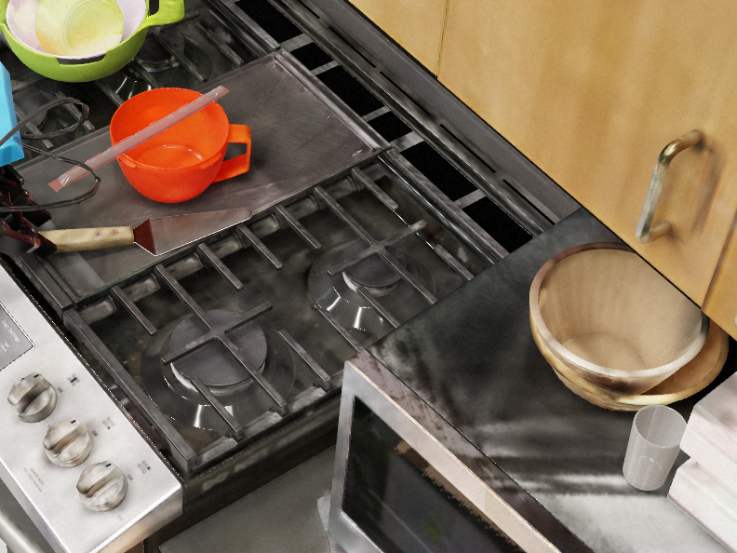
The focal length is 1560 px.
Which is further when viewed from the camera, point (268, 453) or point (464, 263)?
point (464, 263)

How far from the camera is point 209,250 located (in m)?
1.80

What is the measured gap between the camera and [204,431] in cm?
171.5

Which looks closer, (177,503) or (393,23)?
(393,23)

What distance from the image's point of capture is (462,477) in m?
1.37

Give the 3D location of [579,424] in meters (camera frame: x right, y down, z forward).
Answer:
(0.190, 0.133, 1.406)

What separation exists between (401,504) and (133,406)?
346 millimetres

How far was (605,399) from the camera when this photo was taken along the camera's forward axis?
1.37 metres

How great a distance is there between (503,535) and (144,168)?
0.66 metres

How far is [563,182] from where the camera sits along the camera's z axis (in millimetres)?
1333

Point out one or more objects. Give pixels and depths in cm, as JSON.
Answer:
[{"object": "utensil", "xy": [162, 231], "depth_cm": 181.9}, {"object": "stove knob", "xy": [99, 494], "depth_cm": 159.2}]

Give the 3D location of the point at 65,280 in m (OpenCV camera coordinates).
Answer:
(-0.345, 0.005, 1.764)

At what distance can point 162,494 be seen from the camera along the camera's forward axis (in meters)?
1.60

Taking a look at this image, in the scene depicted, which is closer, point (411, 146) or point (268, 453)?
point (268, 453)

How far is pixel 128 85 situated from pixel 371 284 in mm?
485

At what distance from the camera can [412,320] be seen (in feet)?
4.84

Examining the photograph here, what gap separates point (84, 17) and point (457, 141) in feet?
1.60

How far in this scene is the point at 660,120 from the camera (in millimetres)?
1200
